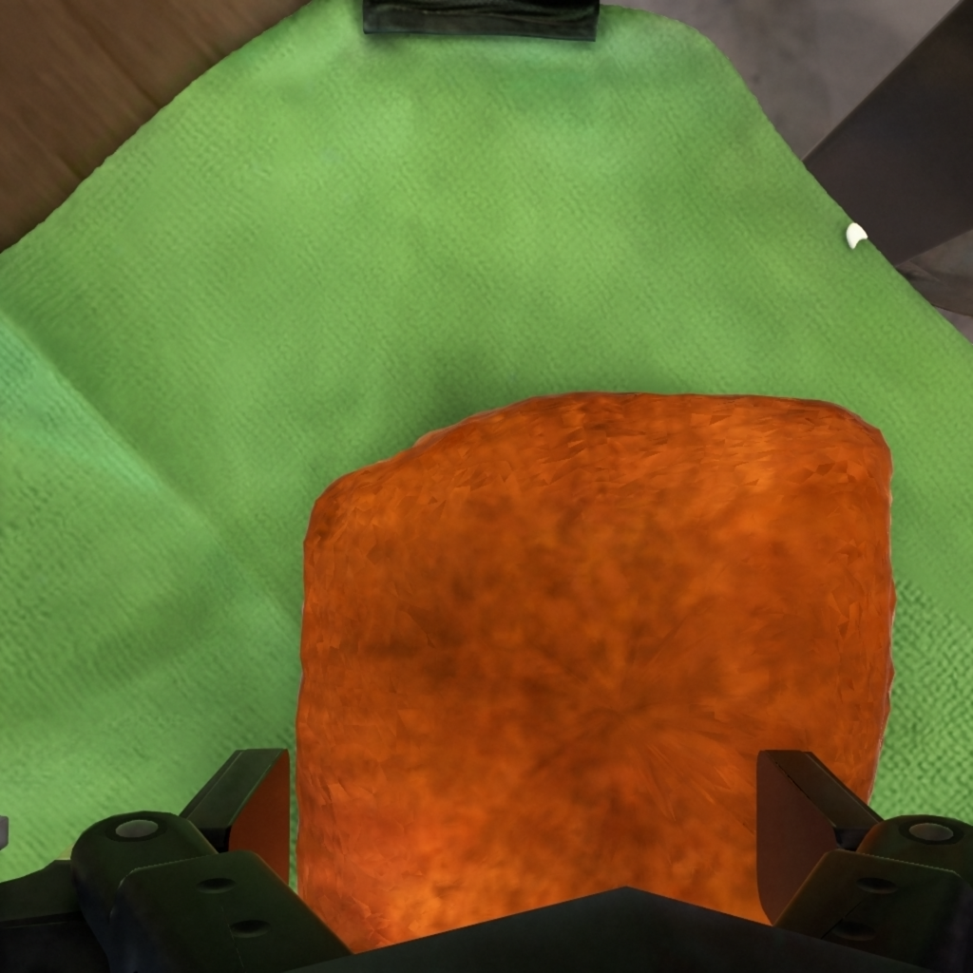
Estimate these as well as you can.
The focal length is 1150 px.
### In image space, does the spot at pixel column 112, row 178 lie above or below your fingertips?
above

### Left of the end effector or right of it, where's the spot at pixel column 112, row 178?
left

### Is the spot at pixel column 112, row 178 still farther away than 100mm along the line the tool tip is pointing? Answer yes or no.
no

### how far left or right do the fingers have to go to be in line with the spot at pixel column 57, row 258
left by 96mm

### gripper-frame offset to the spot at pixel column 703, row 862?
right by 30mm, down by 15mm and forward by 19mm

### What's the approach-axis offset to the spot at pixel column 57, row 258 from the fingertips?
80mm

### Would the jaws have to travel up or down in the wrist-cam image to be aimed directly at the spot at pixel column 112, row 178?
up

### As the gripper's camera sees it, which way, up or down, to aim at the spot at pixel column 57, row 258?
up

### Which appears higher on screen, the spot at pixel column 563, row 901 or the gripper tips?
the gripper tips

